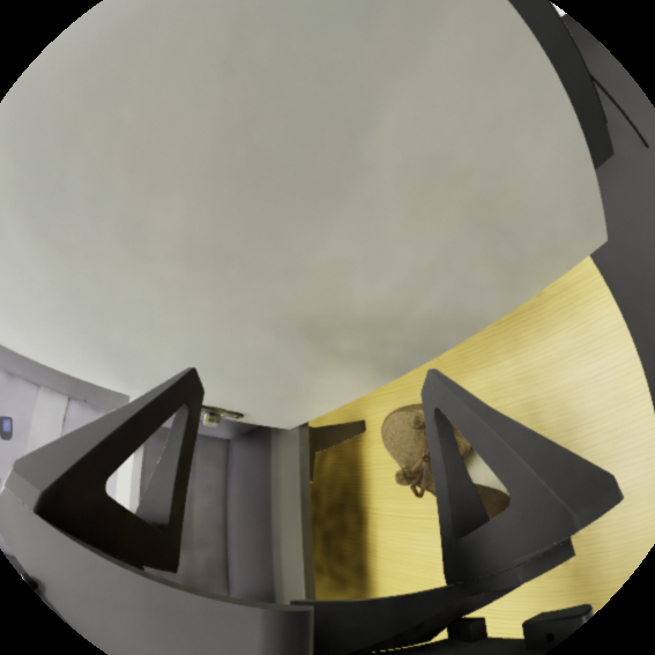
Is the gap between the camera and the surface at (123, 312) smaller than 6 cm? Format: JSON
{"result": false}
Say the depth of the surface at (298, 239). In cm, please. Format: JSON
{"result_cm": 9.8}
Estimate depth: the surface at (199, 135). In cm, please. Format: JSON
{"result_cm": 6.1}
